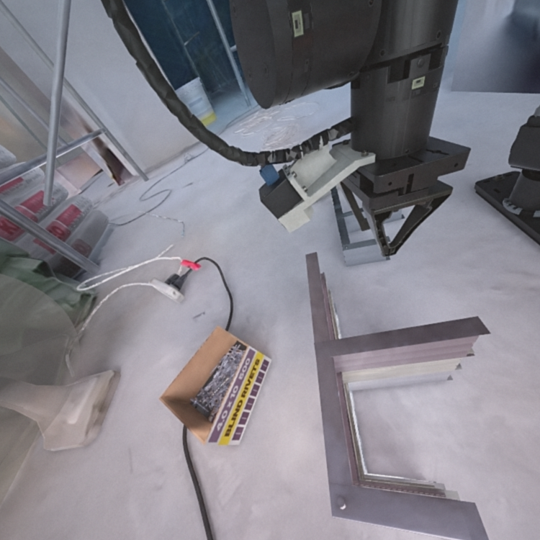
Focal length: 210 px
estimated 3D distance, the metal strip group seen at column 412, row 343 to pixel column 537, row 160 (centimeters): 33
depth reading for the metal strip group seen at column 412, row 343 (centimeters): 18
pixel column 532, row 163 z-depth (centimeters): 29
pixel column 510, row 181–pixel column 336, row 55 distance (centimeters): 51
pixel column 537, row 160 range from camera (centimeters): 28
